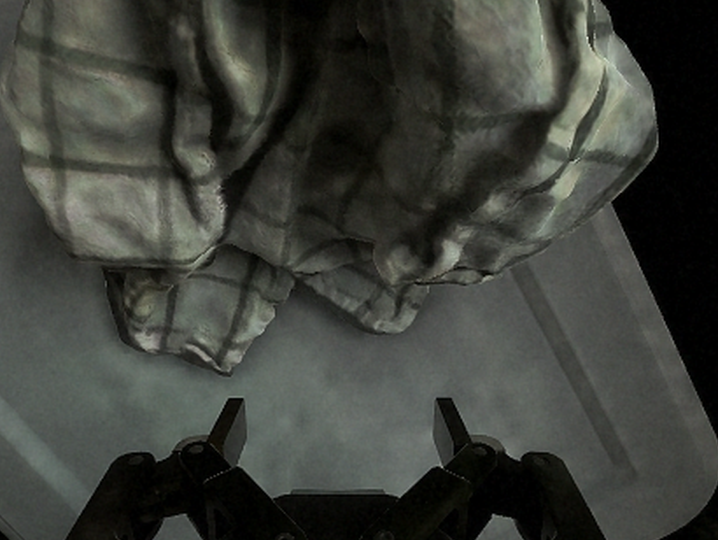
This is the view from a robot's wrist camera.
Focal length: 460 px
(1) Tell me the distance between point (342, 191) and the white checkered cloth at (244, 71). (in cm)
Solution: Roughly 5.8 cm.
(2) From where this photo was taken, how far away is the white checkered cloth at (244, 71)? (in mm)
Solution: Roughly 140 mm.
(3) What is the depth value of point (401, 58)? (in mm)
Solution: Roughly 129 mm.
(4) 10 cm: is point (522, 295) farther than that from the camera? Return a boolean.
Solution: True
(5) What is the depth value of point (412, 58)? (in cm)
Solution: Roughly 12.5 cm.
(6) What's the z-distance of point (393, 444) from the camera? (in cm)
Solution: Roughly 28.5 cm.
